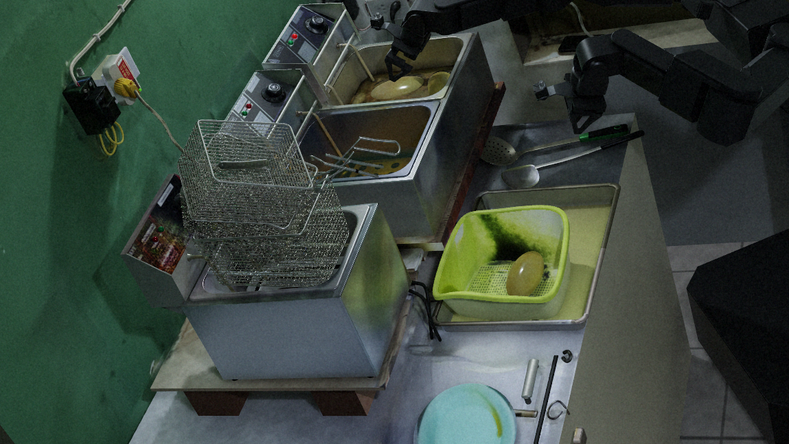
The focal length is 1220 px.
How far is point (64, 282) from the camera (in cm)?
251.0
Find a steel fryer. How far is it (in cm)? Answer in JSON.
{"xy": [243, 328], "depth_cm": 237.8}
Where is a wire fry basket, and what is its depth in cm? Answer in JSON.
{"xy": [239, 165], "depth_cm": 219.8}
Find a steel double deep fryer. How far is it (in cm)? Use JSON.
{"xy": [461, 106], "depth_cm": 281.3}
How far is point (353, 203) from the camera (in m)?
2.638
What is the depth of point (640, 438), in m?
2.864
